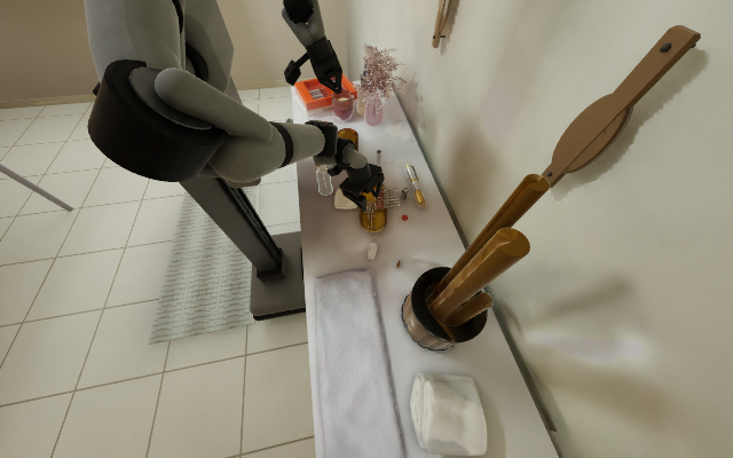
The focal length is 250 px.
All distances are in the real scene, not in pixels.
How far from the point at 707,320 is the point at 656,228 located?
4.28 inches

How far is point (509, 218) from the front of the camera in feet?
0.94

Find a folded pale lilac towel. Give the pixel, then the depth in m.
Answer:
[357, 400], 0.525 m

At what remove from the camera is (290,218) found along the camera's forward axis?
1.81 m

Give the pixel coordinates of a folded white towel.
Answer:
(451, 397)

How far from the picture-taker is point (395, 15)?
1063mm

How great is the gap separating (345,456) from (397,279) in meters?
0.39

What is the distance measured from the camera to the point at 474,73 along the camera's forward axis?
1.982 feet

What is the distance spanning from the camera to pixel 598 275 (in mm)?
384

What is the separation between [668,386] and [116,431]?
6.321 feet

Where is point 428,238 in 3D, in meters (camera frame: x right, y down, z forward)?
(0.191, 0.030, 0.754)

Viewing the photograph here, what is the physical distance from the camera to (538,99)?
0.44 meters

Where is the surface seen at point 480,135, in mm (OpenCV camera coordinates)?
(287, -235, 618)

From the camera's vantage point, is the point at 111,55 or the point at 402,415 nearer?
the point at 111,55

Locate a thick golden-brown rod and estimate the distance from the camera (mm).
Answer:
(498, 254), 268 mm

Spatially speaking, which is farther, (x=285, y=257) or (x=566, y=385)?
(x=285, y=257)

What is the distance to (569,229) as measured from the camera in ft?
1.38

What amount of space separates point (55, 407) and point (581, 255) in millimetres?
2190

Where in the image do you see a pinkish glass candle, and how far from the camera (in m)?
[346,108], 0.990 m

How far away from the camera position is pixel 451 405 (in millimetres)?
481
